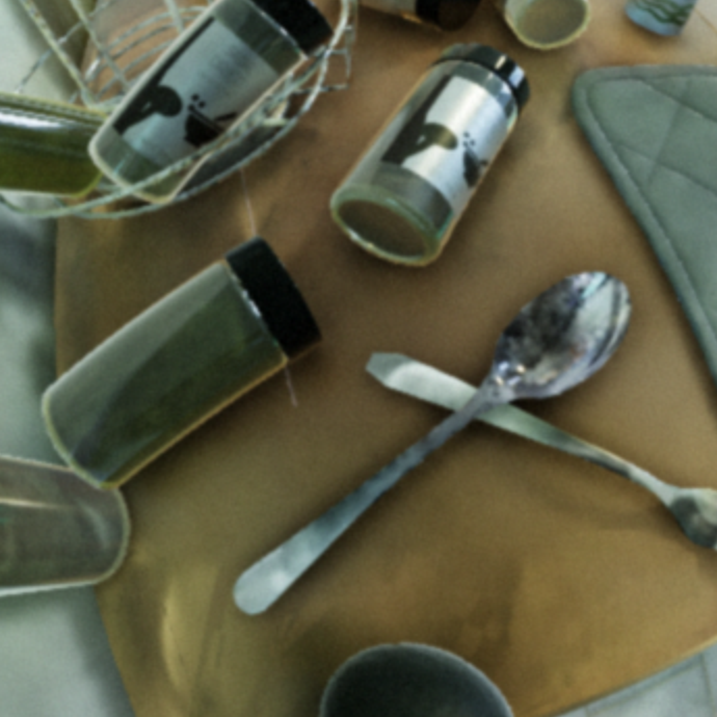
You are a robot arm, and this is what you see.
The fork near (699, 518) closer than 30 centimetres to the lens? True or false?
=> true
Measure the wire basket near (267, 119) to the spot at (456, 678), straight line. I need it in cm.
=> approx. 22.2 centimetres
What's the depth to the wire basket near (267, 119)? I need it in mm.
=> approx. 206 millimetres
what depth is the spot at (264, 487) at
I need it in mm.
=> approx. 171 millimetres
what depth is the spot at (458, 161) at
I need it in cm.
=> approx. 16.3 centimetres
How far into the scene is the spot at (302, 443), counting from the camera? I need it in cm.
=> approx. 17.5 centimetres
